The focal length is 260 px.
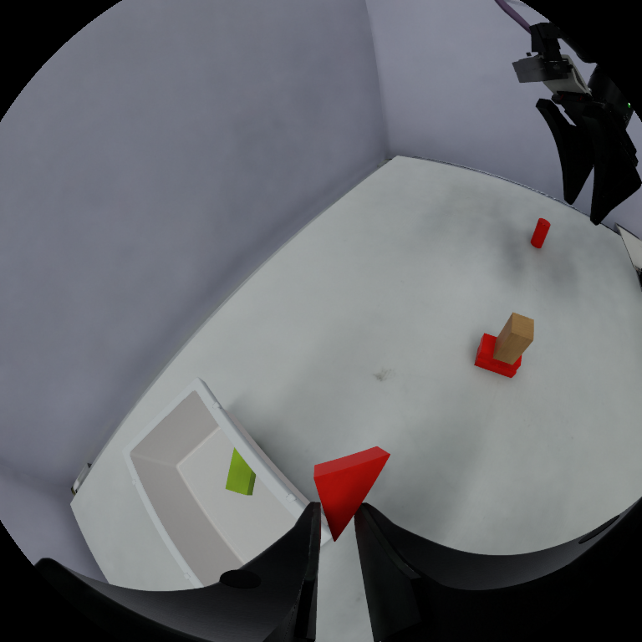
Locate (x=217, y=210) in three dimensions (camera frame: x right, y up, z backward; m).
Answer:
(-0.173, 0.186, -0.387)

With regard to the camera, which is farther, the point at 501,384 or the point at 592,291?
the point at 592,291

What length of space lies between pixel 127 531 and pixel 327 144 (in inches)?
31.64

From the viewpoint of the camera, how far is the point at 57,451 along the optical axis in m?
0.246

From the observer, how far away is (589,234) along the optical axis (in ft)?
1.102

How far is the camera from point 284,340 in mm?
327

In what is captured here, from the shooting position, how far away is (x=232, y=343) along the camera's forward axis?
1.116 ft

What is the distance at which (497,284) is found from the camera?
0.313 m

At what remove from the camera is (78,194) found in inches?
7.69

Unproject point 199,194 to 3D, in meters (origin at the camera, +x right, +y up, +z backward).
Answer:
(-0.191, 0.199, -0.345)

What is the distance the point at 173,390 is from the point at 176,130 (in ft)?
1.216

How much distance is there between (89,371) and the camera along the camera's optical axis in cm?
29.0

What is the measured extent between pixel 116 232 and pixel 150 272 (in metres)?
0.086

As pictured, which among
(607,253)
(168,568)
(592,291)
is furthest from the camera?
(607,253)

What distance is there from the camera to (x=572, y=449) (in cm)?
16.6

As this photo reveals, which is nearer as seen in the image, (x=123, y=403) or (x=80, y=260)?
(x=80, y=260)

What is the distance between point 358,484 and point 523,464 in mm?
222
